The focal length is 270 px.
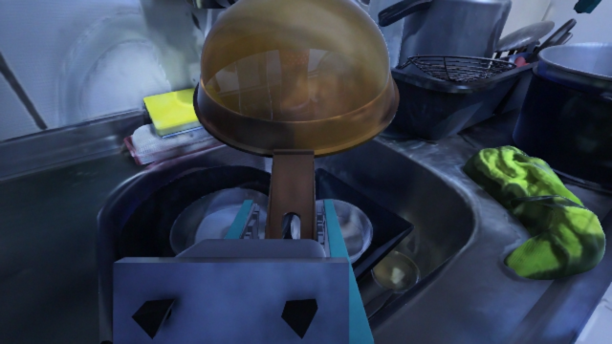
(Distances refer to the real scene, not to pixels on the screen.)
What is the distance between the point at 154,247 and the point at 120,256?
0.07 meters

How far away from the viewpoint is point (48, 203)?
0.33m

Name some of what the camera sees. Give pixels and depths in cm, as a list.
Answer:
- large round container [591,60]: 44.9 cm
- green cloth [508,168]: 33.4 cm
- orange-brown kitchen utensil [313,81]: 16.9 cm

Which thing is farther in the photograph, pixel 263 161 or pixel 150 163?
pixel 263 161

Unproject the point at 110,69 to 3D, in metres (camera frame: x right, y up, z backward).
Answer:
(-0.279, 0.147, -0.384)

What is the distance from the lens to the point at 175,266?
0.101ft

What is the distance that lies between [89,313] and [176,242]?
12.3cm

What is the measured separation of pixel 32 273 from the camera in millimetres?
248

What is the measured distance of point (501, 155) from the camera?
0.34 m

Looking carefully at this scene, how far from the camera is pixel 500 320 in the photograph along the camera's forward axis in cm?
21.7

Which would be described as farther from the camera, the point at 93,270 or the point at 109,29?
the point at 109,29

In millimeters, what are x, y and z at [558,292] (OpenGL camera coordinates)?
(219, -105, -233)

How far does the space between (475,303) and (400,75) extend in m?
0.32

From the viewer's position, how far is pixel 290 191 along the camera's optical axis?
0.16 m

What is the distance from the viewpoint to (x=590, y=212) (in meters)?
0.27

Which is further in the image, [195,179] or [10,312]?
[195,179]

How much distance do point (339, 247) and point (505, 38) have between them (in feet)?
2.30

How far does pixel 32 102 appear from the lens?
1.166 feet
